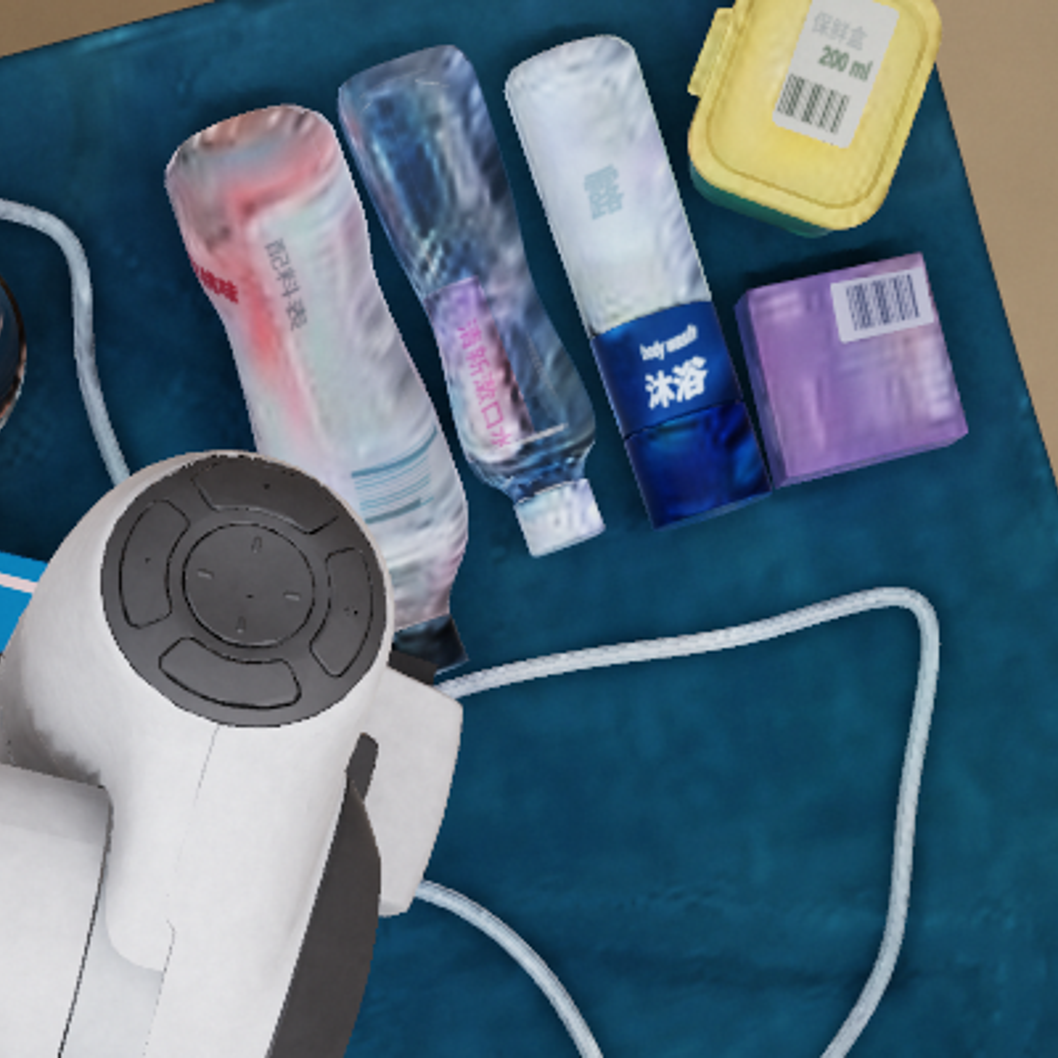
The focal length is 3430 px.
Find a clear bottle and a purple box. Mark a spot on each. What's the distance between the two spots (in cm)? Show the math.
Clear bottle: at (517, 363), depth ~ 123.3 cm
Purple box: at (860, 390), depth ~ 124.7 cm
Difference across the image ~ 12.5 cm
Depth difference = 124.7 - 123.3 = 1.4 cm
Total distance = sqrt(difference across the image**2 + depth difference**2) = sqrt(12.5**2 + 1.4**2) = 12.6 cm
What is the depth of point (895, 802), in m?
1.270
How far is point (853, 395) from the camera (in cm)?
124.7
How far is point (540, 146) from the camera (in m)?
1.250
